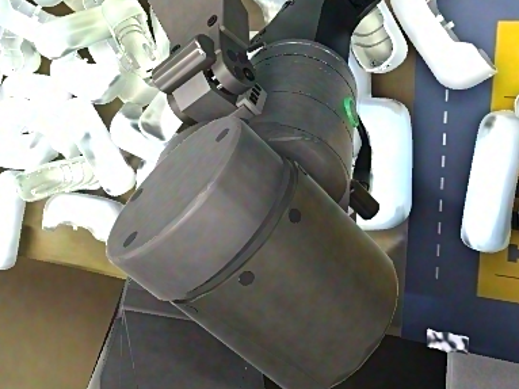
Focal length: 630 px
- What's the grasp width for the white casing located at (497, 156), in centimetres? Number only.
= 3.1
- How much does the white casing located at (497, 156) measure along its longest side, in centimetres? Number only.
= 9.3
